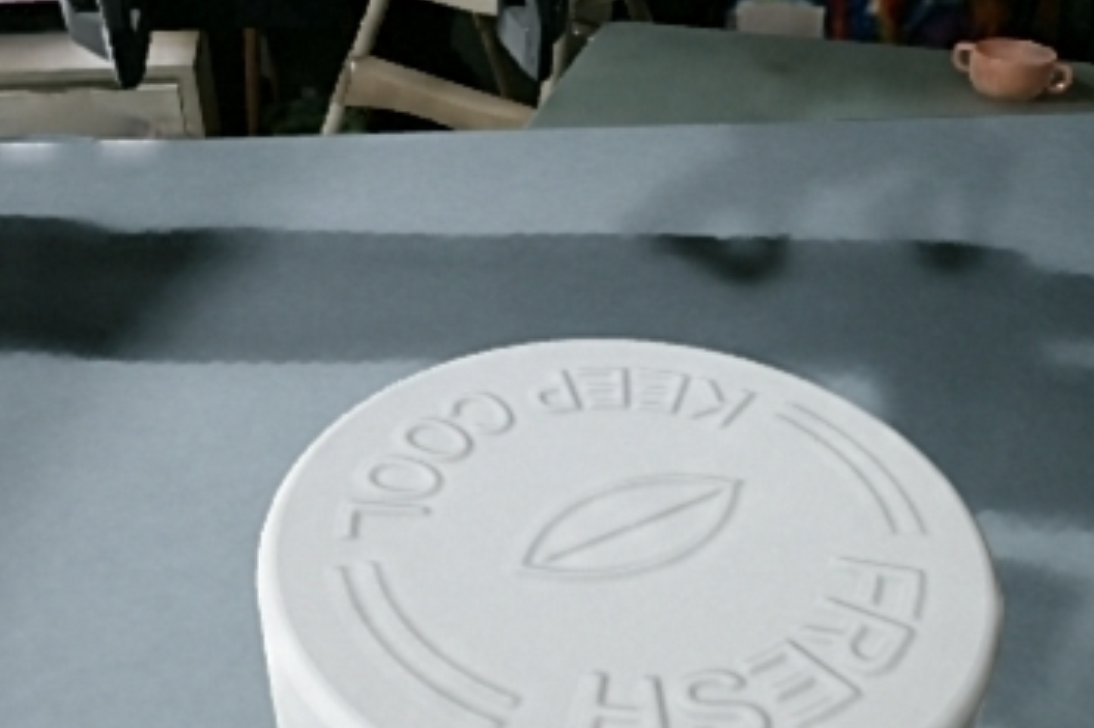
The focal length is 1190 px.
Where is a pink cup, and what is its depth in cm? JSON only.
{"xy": [1002, 73], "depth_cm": 152.4}
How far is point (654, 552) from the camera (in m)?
0.064
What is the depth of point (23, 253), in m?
0.532
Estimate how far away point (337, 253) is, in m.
0.544
